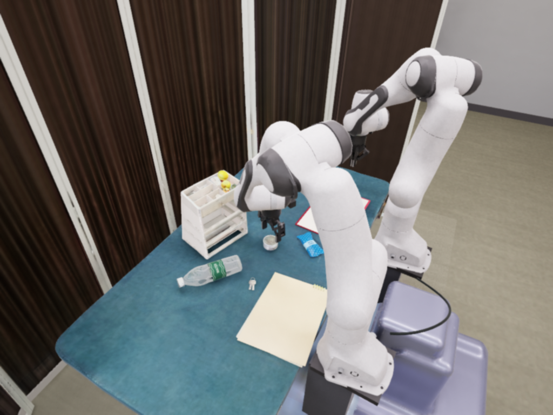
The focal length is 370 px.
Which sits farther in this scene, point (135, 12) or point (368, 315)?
point (135, 12)

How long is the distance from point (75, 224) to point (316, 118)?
5.057 ft

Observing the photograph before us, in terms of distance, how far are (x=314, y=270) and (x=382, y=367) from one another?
436 mm

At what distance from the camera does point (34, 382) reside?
163.9 cm

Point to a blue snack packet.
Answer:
(310, 245)

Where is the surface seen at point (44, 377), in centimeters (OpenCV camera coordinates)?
(-106.1, 77.5, 168.1)

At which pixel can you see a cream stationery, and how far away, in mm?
(288, 300), 1249 mm

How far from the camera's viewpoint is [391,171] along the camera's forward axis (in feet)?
8.325

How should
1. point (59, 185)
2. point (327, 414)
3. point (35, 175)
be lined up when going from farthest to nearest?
point (59, 185)
point (35, 175)
point (327, 414)

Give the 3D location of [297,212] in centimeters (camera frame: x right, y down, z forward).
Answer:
(9.3, 2.2, 161.1)

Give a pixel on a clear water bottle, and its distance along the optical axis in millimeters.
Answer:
[234, 266], 1300 millimeters

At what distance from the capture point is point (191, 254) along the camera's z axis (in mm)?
1407

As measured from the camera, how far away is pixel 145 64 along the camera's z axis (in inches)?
67.49

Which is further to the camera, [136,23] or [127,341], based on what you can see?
[136,23]

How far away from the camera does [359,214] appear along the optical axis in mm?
751

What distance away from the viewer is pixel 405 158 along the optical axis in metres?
1.143

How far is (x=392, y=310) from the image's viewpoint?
1194mm

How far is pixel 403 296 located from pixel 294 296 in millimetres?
368

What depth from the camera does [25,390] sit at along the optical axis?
1.608m

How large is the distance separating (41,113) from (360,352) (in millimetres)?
1327
